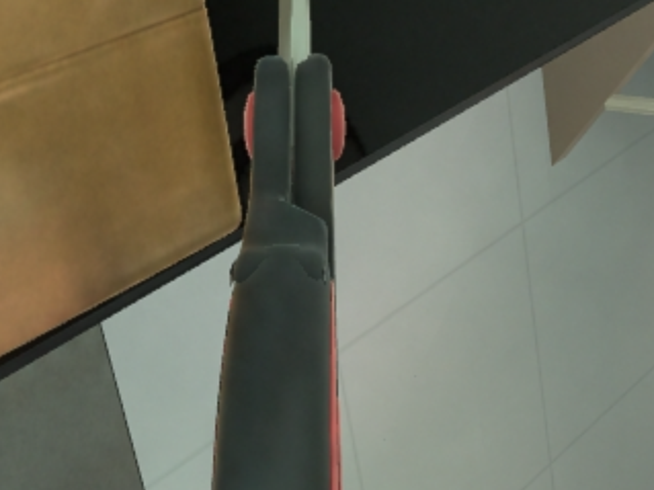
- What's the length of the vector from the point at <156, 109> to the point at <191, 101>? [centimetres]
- 0.8 centimeters.
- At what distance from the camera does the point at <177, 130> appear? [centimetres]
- 24.4 centimeters.
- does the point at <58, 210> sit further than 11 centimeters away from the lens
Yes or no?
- Yes.
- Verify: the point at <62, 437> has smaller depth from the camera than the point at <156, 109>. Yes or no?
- No.
